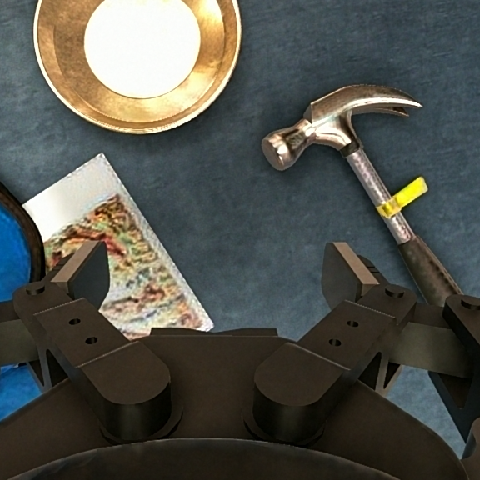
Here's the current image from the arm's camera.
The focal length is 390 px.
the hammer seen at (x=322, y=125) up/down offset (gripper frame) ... up: 4.2 cm
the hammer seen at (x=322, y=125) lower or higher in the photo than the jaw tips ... higher
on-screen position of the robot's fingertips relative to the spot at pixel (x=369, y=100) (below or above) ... below
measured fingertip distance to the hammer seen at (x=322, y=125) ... 14.0 cm
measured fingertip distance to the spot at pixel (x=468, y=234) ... 20.6 cm
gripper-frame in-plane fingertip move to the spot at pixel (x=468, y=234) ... right: 17.4 cm, down: 3.0 cm
